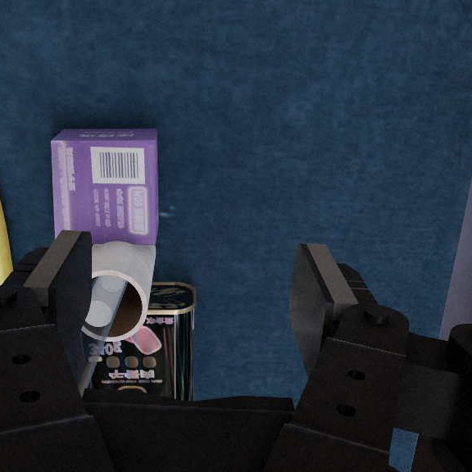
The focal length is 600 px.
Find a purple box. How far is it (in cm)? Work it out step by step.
Location: (115, 194)
Opposite edges: (104, 128), (104, 243)
Size in the image = 243 − 128 = 115 px
True size ≈ 7.7 cm
Distance from the camera = focal length × true size / size in the image = 600 × 7.7 / 115 = 40.2 cm
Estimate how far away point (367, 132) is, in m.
0.432
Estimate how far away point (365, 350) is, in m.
0.092
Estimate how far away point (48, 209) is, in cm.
43.7
